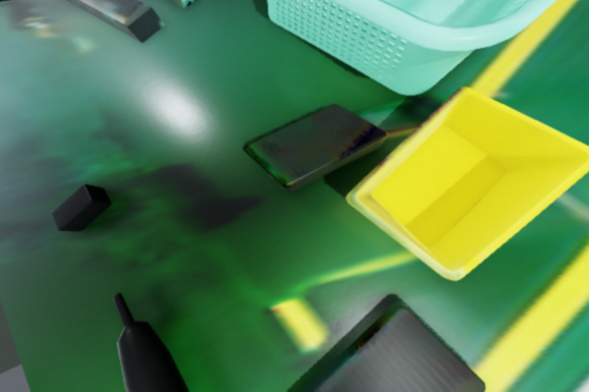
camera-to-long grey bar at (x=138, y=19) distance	32.3 centimetres
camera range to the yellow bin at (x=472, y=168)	20.1 centimetres
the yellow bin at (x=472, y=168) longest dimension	14.8 centimetres
